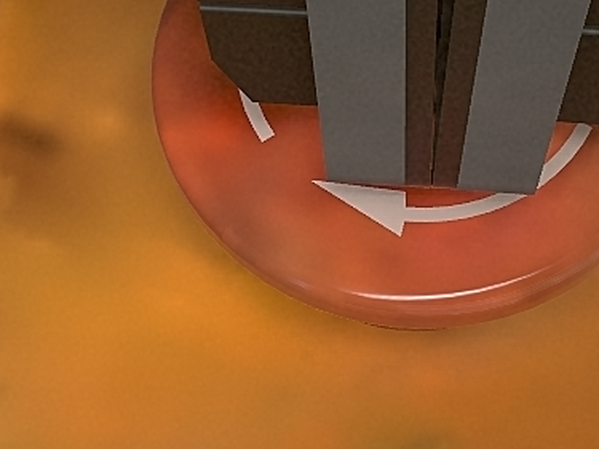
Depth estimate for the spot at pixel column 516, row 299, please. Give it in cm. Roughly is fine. Roughly 9 centimeters from the viewpoint.
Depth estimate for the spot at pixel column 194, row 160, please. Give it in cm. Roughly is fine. Roughly 9 centimeters from the viewpoint.
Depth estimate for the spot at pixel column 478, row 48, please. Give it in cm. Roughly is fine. Roughly 7 centimeters from the viewpoint.
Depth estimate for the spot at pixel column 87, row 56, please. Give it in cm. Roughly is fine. Roughly 12 centimeters from the viewpoint.
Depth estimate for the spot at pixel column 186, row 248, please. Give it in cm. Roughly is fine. Roughly 11 centimeters from the viewpoint.
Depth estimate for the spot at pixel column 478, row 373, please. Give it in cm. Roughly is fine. Roughly 11 centimeters from the viewpoint.
